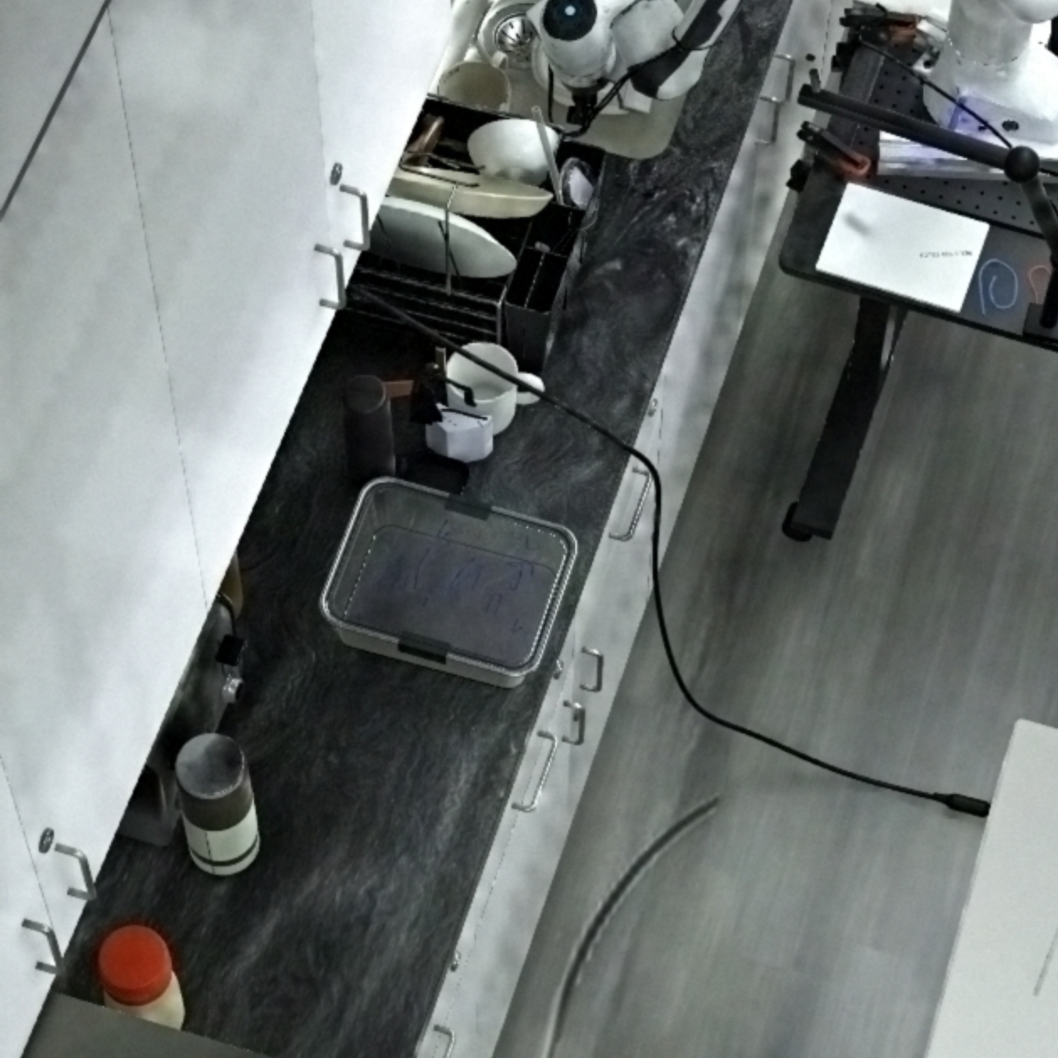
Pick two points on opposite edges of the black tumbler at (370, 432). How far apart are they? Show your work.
Physical span ≈ 5.8 cm
Endpoints: (343, 434), (391, 431)
Span in pixels = sqrt((391 - 343)^2 + (434 - 431)^2) = 48 px
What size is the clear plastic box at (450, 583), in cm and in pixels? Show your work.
Physical span ≈ 27.1 cm
Endpoints: (336, 551), (556, 614)
Span in pixels = sqrt((556 - 336)^2 + (614 - 551)^2) = 229 px
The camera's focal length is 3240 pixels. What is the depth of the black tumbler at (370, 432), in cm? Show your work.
Distance from the camera = focal length * physical span / span in pixels = 3240 * 5.8 / 48 = 391.5 cm
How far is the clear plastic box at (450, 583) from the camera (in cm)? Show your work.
Distance from the camera = focal length * physical span / span in pixels = 3240 * 27.1 / 229 = 383.4 cm
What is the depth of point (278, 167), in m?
3.14
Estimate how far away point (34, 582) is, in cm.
272.7
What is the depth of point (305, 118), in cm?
319.3
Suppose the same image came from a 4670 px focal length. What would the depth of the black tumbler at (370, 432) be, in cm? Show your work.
Distance from the camera = focal length * physical span / span in pixels = 4670 * 5.8 / 48 = 564.3 cm
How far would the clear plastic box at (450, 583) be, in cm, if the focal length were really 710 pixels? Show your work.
Distance from the camera = focal length * physical span / span in pixels = 710 * 27.1 / 229 = 84.0 cm
